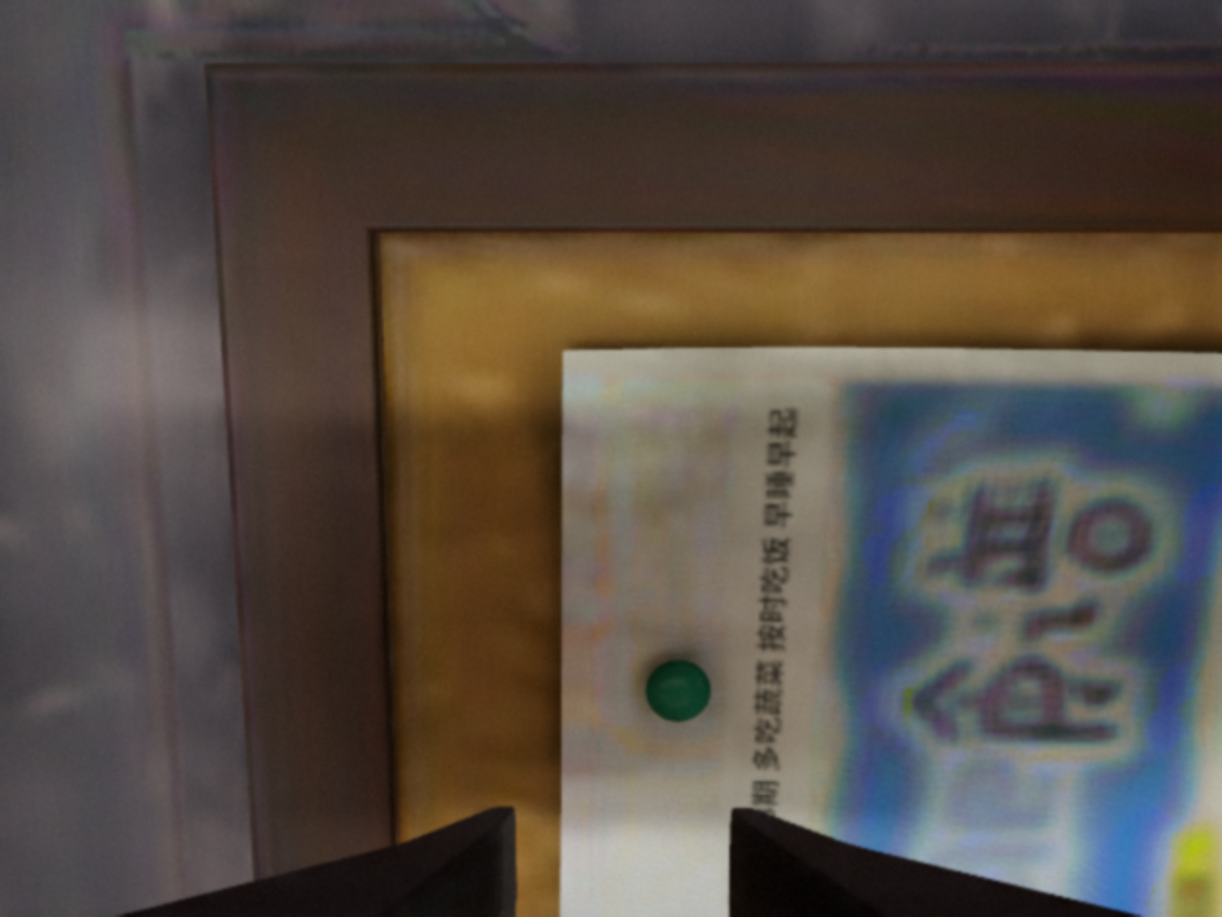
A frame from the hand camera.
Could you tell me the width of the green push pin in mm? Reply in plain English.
The green push pin is roughly 11mm across.
